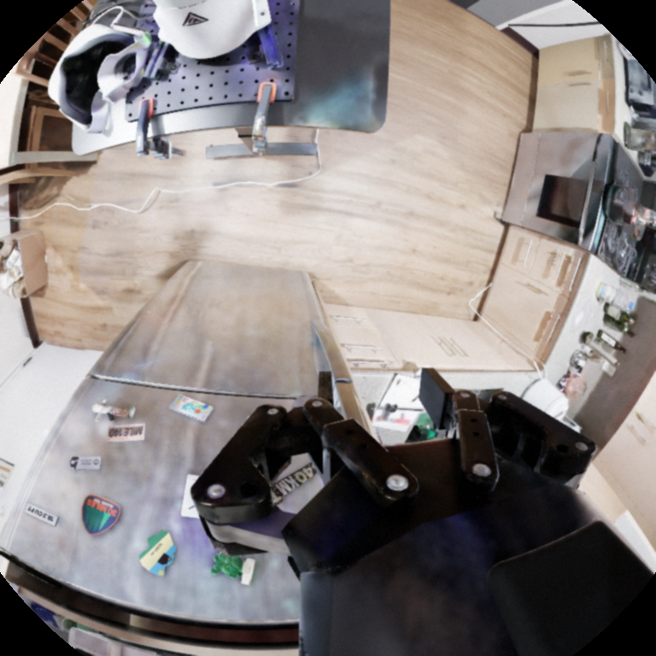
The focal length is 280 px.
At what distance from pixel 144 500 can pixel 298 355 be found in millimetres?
585

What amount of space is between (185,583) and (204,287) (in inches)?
44.88

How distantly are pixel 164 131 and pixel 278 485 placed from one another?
2.148 feet

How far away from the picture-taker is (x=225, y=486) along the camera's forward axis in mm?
66

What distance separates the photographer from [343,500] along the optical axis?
0.07m

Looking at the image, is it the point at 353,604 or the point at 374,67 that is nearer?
the point at 353,604

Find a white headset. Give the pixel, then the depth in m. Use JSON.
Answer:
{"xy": [96, 110], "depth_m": 0.266}

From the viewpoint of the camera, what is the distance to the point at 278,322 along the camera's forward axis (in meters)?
1.01

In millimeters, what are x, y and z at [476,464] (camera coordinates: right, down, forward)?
(43, 39, 67)

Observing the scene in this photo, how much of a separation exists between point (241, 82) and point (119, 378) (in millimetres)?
701

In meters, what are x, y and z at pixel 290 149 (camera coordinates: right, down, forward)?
(-0.202, -0.972, 1.311)

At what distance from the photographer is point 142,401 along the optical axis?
0.53m

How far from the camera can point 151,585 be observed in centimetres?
21.8

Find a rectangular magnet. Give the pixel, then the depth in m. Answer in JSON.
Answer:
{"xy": [113, 431], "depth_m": 0.430}

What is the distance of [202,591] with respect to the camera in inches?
9.43

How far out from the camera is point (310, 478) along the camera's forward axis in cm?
46.7

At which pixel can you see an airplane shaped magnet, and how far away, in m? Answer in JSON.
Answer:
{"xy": [110, 411], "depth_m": 0.445}

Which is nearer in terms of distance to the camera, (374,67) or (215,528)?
(215,528)

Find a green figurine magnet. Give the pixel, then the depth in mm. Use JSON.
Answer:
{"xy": [221, 560], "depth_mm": 283}

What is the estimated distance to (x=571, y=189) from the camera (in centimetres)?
110.1

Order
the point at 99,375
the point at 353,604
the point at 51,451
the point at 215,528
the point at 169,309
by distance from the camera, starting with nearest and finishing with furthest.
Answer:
the point at 353,604 → the point at 215,528 → the point at 51,451 → the point at 99,375 → the point at 169,309
